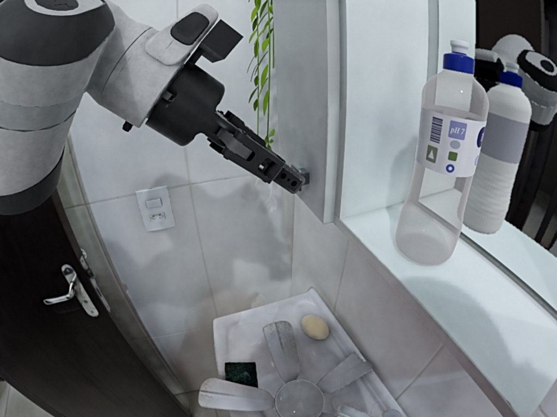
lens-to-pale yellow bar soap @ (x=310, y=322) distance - 61.4 cm
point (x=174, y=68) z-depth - 18.9 cm
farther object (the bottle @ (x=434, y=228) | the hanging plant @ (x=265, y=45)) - The hanging plant
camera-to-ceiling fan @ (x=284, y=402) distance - 39.3 cm
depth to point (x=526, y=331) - 14.1 cm
